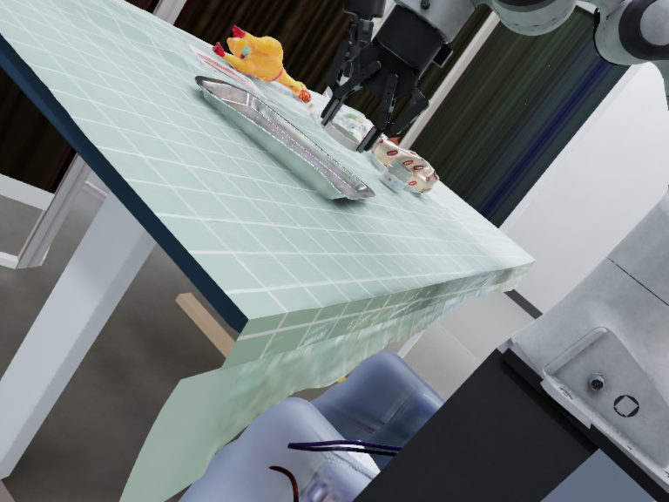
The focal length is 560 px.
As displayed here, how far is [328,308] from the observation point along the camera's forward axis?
1.419 feet

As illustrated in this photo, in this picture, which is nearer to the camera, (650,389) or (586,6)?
(650,389)

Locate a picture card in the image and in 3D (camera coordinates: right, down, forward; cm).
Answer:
[236,76], at (-17.1, -30.5, 97.9)

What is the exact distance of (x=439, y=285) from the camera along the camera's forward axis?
701mm

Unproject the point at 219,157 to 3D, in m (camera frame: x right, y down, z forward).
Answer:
(-0.115, -0.093, 0.557)

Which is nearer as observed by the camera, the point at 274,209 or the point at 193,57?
the point at 274,209

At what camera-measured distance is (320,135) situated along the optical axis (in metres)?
1.023

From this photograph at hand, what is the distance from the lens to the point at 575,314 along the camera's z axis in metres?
0.607

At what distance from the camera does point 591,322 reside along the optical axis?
584mm

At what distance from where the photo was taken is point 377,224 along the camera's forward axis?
739mm

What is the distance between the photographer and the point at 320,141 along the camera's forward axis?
96.5 centimetres

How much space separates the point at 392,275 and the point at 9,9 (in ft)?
1.481

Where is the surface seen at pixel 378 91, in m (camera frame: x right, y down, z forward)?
(0.055, -0.199, 0.702)

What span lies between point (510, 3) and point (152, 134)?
367mm

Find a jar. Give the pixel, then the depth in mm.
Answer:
(395, 183), 1006 mm

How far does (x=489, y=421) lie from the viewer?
62.6 centimetres

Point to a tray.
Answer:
[238,100]

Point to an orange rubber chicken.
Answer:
[260, 55]

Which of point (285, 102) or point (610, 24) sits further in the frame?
point (285, 102)

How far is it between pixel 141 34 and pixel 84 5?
0.259 ft

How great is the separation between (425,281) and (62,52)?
44.2 cm
